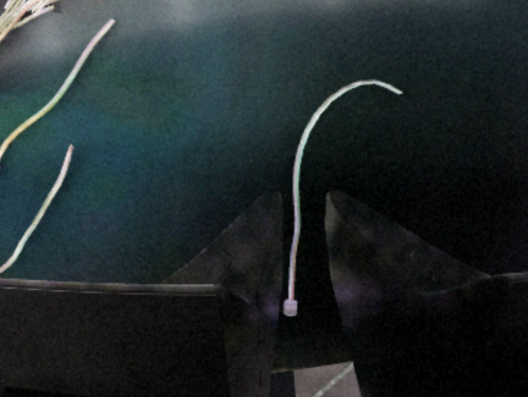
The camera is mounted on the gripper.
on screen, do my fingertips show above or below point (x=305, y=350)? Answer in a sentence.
In the photo, the fingertips are above point (x=305, y=350).
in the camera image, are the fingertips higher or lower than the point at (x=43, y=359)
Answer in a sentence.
The fingertips are higher in the camera image.
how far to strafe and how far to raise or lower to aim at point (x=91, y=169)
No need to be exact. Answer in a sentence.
Lining up the fingers on point (x=91, y=169) means moving them 2 in left and 0 in up.
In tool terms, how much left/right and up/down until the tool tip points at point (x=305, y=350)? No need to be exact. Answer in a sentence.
In its own frame, the gripper should go toward point (x=305, y=350) by 0 in right and 2 in down.
